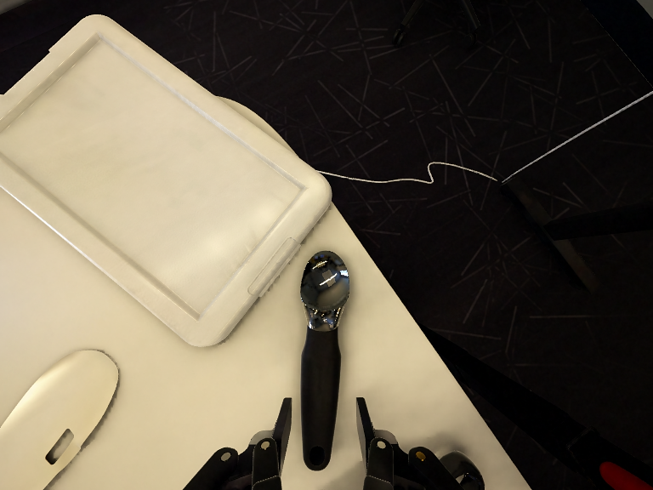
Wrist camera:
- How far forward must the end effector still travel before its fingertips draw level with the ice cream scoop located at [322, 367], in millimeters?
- 11 mm
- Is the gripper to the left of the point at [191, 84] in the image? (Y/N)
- N
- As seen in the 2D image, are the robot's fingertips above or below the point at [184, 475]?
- above
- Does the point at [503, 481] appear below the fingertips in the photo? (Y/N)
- Y
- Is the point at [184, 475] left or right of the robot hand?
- left
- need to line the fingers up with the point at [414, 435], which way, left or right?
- right
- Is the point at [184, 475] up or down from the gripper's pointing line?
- down
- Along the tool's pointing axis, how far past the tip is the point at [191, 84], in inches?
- 0.8 in
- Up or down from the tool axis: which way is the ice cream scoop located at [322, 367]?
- up
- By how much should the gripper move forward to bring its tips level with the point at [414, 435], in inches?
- 1.5 in
